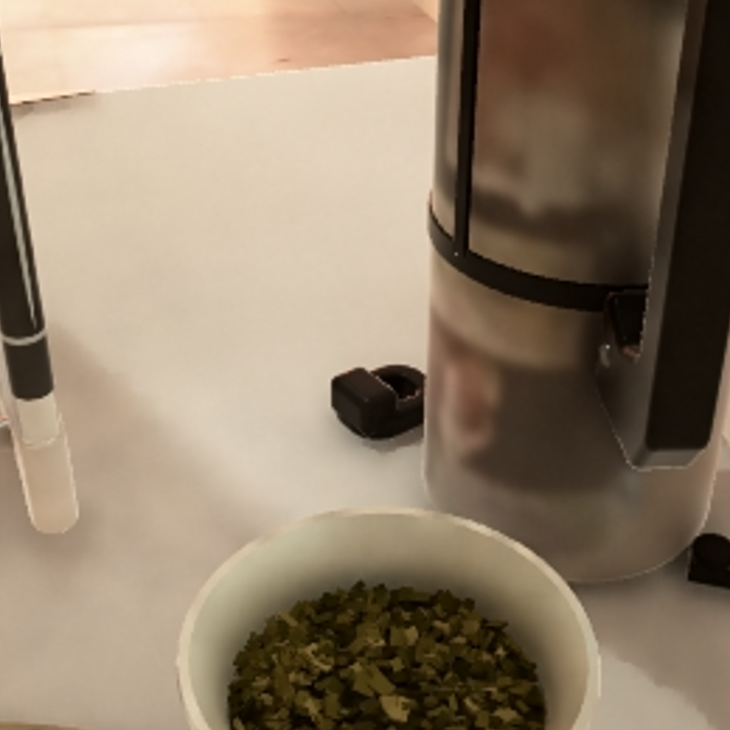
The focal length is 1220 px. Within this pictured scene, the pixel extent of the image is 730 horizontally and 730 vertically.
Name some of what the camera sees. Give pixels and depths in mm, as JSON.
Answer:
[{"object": "loose yerba", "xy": [419, 655], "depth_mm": 256}]

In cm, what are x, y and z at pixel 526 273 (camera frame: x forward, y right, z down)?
(34.7, 4.6, -2.6)

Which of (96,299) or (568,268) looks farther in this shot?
(96,299)

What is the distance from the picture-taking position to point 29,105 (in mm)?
763

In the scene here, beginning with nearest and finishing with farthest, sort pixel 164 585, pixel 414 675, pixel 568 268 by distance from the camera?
pixel 414 675, pixel 568 268, pixel 164 585

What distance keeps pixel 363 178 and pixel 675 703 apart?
0.379m

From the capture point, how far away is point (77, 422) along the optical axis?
479mm

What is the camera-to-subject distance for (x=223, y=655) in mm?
256

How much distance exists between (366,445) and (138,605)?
0.370ft

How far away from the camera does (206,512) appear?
435mm

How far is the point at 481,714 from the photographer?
24.6 cm

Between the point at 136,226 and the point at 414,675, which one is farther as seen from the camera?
the point at 136,226

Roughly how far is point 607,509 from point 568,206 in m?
0.106

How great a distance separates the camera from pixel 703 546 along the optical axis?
405 mm

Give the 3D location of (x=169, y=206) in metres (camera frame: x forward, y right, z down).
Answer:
(0.641, -0.104, -0.085)

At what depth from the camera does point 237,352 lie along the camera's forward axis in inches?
20.56

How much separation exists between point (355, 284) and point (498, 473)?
201mm

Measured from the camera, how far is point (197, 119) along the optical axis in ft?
2.440
